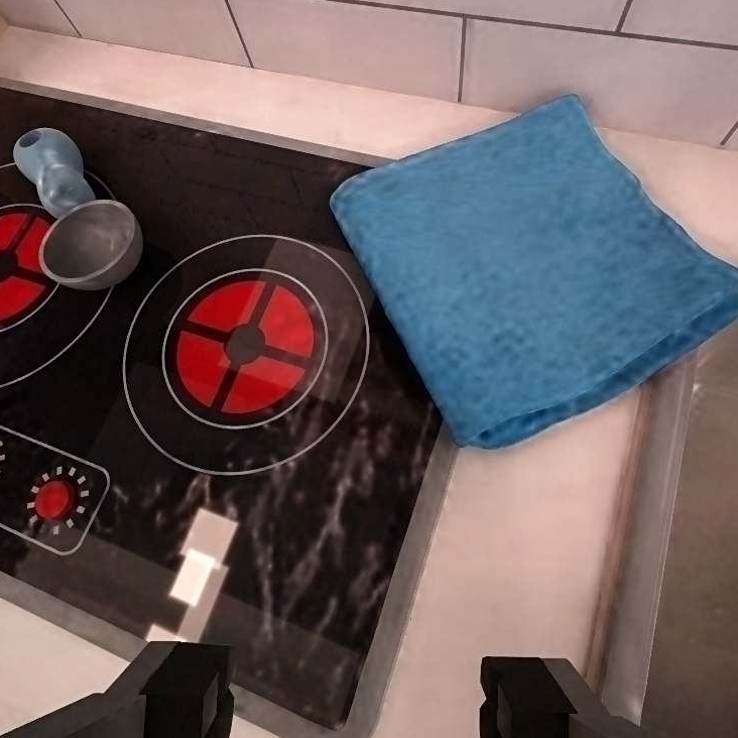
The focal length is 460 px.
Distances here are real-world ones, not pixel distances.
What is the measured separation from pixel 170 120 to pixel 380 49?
9.6cm

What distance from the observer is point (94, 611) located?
142 mm

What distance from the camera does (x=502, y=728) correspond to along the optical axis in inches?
2.74

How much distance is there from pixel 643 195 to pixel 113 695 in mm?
197

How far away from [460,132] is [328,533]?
164 millimetres

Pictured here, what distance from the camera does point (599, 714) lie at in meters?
0.066

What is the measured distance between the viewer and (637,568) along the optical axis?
5.07 inches

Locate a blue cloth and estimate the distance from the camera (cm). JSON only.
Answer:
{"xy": [538, 230], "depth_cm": 15.8}

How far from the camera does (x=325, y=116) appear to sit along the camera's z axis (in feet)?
0.657

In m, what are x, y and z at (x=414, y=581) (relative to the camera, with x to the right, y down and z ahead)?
(0.013, 0.062, 0.135)

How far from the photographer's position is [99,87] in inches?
8.71

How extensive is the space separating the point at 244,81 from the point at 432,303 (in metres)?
0.148

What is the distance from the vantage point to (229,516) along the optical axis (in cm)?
14.7

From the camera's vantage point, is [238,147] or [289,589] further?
[238,147]

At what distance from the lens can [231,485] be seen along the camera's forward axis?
15.0 cm

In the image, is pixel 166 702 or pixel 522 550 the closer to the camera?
pixel 166 702

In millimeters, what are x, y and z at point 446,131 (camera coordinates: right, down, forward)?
(32, -98, 191)
